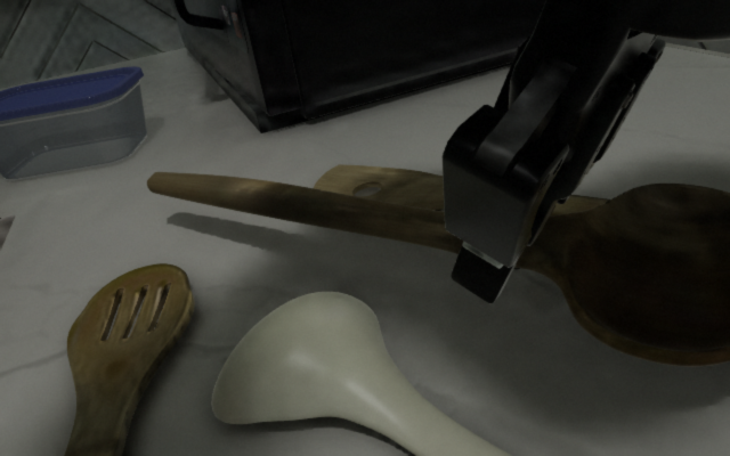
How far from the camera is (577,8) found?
0.147m

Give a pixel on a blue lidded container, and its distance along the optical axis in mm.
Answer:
(122, 121), 533 mm

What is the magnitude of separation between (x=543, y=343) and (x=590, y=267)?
46mm

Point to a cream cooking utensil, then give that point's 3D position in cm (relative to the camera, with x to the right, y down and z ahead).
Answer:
(358, 377), at (-0.2, 5.6, 21.9)

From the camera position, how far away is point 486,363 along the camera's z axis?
244mm

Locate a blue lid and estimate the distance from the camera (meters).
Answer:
[21,95], 0.582 meters

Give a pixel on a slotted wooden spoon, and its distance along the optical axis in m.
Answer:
(112, 397), 0.250 m

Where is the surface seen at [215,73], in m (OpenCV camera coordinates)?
(-0.194, -0.200, 0.751)

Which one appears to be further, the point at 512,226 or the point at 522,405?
the point at 522,405

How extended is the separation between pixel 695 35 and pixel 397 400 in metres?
0.149

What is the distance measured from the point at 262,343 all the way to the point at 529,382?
107 mm

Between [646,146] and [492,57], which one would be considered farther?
[492,57]

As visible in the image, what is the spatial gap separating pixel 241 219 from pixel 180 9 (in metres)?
0.281

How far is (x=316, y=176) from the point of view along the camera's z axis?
0.445 metres

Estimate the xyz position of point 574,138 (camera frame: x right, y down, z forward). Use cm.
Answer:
(6.2, -2.7, 17.3)

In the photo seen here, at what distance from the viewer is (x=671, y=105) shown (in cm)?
45.8

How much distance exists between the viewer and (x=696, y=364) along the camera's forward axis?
18.0 cm

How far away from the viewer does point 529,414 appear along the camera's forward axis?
217 millimetres

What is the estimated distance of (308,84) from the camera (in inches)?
21.04

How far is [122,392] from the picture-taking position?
251 millimetres
